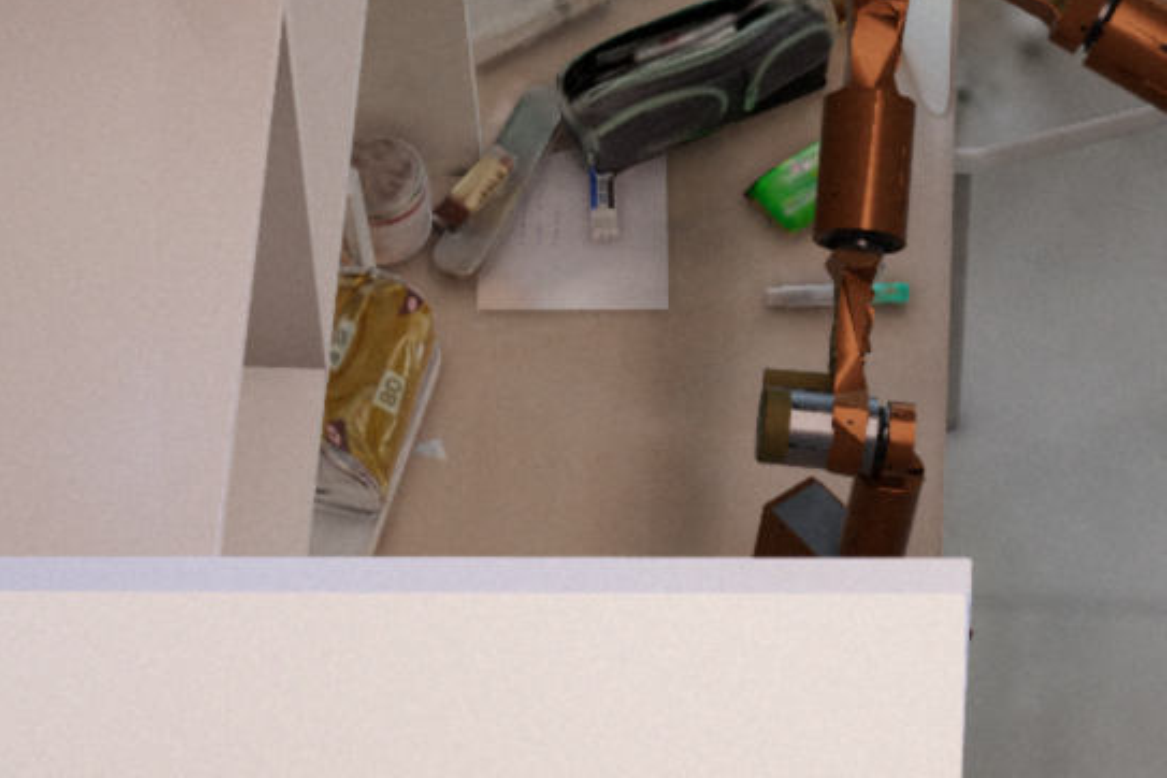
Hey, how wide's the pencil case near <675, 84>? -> I'd estimate 0.10 m.
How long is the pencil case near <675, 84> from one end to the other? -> It measures roughly 0.22 m.
